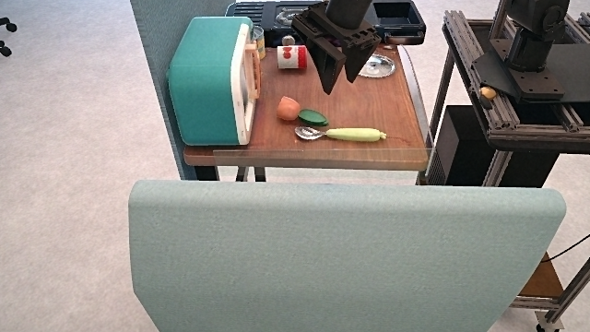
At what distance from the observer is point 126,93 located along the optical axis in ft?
6.932

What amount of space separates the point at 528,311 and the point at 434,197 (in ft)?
3.156

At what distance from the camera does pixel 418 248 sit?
51.9 cm

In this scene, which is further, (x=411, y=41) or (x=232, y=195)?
(x=411, y=41)

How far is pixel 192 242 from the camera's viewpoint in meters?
0.534

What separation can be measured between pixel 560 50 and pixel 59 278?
4.849ft

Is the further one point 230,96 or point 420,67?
point 420,67

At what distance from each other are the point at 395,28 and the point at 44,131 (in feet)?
5.486

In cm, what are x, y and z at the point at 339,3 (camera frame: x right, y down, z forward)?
(6.3, -23.0, 58.8)

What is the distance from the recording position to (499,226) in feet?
1.604

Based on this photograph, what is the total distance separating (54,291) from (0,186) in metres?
0.622

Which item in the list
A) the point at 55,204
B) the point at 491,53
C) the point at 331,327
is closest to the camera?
the point at 331,327

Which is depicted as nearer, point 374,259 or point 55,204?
point 374,259

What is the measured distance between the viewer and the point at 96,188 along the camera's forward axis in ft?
5.279

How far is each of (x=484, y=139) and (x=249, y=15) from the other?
0.652 metres

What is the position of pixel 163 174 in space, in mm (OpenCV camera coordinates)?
(-524, 35, 1660)

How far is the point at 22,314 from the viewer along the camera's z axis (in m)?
1.224

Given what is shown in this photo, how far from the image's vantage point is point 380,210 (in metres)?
0.484

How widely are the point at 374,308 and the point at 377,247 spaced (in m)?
0.159

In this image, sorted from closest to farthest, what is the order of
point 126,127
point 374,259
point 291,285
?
1. point 374,259
2. point 291,285
3. point 126,127

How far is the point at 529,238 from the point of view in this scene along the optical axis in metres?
0.498

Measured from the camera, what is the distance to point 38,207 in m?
1.543

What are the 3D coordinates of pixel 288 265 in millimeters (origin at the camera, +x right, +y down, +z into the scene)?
(-9, 132, 555)
